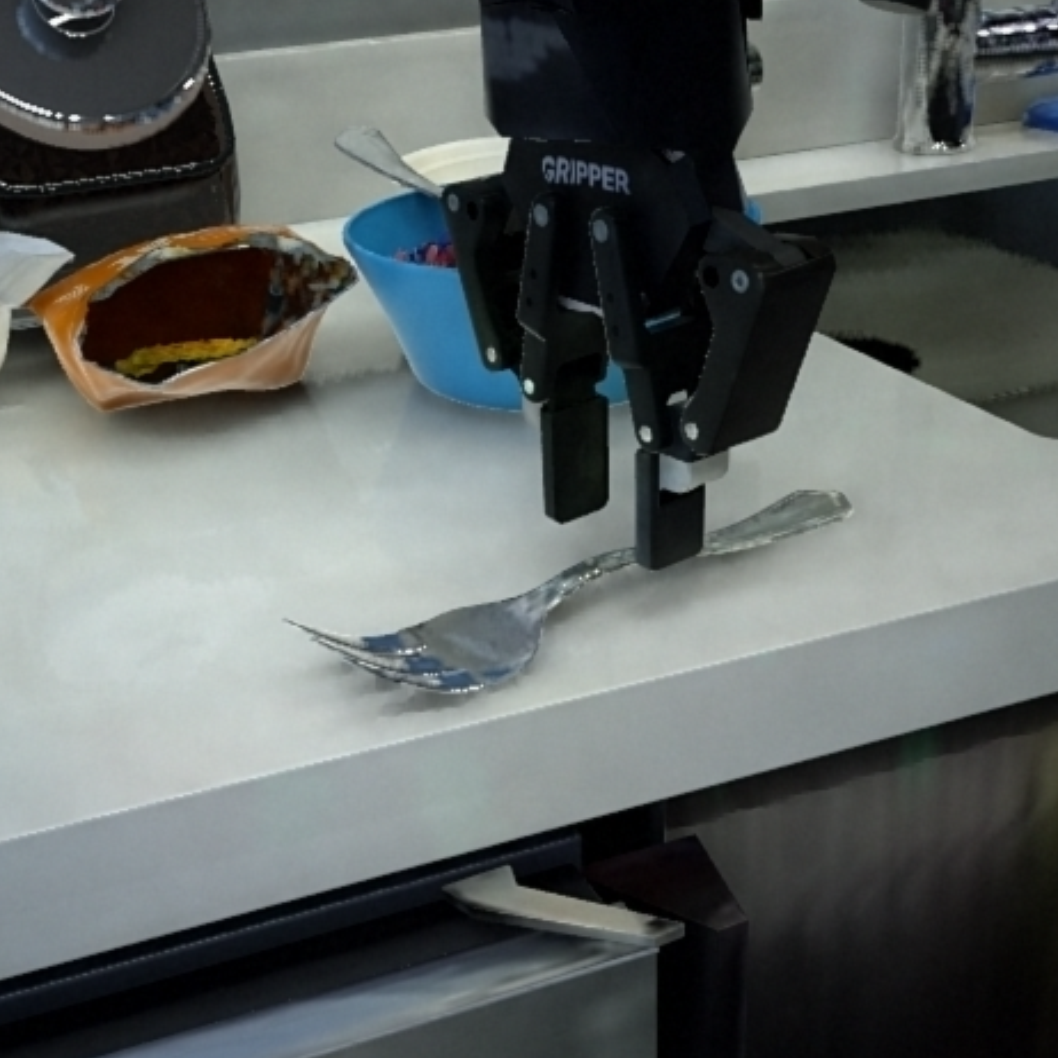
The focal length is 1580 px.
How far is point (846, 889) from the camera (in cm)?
51.8
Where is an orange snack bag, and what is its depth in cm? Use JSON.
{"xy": [204, 305], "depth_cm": 73.1}
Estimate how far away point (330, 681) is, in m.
0.454
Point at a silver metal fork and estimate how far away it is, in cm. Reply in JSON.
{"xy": [463, 640], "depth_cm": 46.6}
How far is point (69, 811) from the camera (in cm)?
40.1
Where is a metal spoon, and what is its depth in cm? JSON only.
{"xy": [360, 145], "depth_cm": 76.9}
